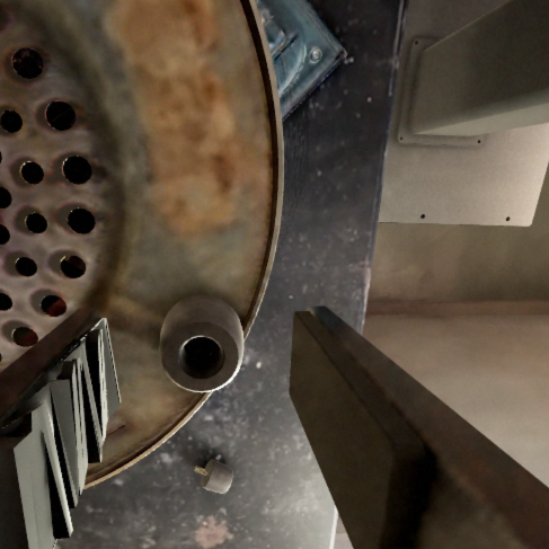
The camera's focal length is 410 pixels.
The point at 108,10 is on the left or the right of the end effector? left
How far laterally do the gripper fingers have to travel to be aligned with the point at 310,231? right: 6.7 cm
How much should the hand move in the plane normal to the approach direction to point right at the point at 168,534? left: 3.1 cm / down: 22.5 cm
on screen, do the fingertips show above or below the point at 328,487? above
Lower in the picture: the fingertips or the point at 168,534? the point at 168,534
